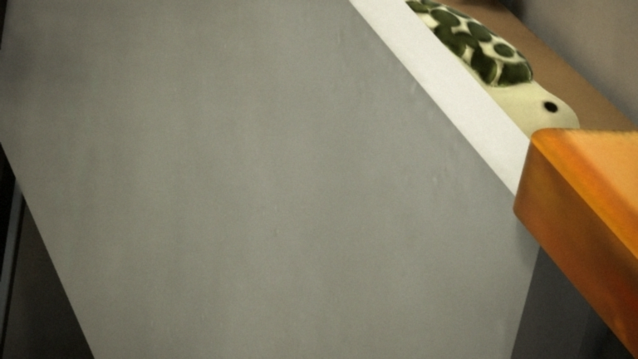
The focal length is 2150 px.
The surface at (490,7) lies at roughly 70.1 cm from the camera.
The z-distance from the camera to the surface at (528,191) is 33.0 cm.
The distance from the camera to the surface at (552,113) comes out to 55.1 cm.
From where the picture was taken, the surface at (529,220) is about 33.0 cm away.
